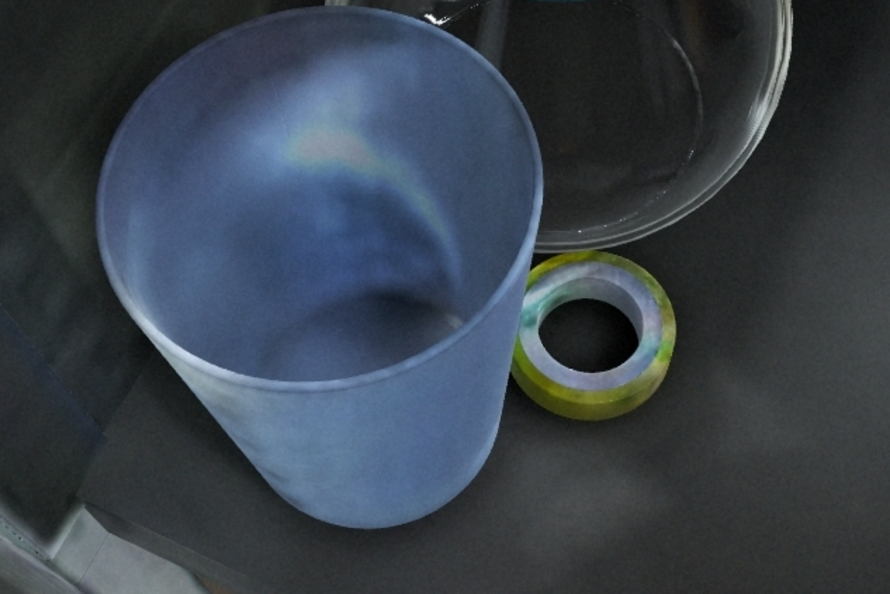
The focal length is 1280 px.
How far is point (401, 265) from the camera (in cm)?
35.1
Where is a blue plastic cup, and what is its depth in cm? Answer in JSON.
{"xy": [400, 209], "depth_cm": 32.8}
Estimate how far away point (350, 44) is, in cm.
27.8
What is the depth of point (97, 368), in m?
0.341
